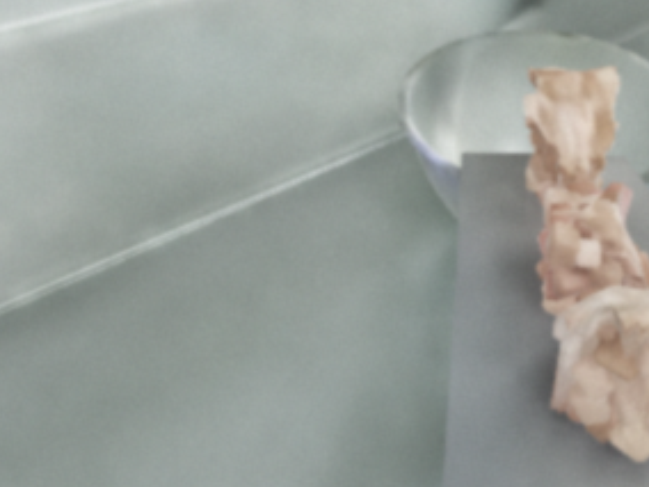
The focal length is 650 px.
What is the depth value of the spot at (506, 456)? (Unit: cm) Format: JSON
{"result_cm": 16.9}
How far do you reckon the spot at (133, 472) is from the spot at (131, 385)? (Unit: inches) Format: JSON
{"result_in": 1.8}
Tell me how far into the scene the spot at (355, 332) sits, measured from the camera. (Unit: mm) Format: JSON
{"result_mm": 352}
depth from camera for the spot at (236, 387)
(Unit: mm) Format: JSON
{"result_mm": 342}
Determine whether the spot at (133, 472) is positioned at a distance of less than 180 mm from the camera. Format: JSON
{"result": false}
